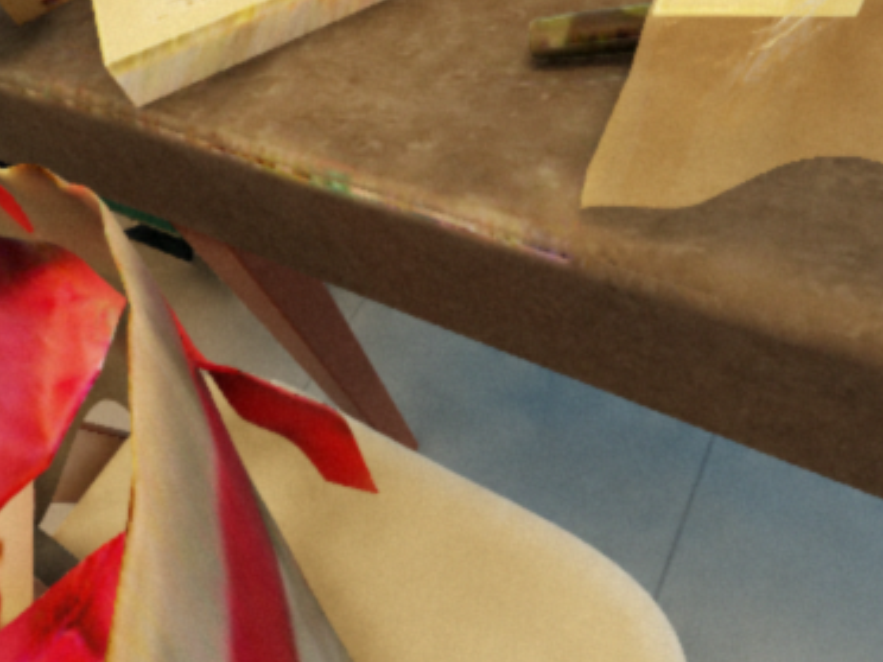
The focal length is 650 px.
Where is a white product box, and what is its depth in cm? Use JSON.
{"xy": [160, 15], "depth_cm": 23.5}
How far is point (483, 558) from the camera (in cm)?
40.0
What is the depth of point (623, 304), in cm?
17.3
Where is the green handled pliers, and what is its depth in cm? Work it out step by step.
Location: (585, 32)
Edges: (588, 10), (594, 56)
Size in pixels = sqrt((594 - 588)**2 + (56 - 10)**2) = 46 px
Actual size ~ 1.4 cm
Distance = focal length * actual size / size in pixels = 650 * 1.4 / 46 = 19.8 cm
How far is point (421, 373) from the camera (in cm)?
101.2
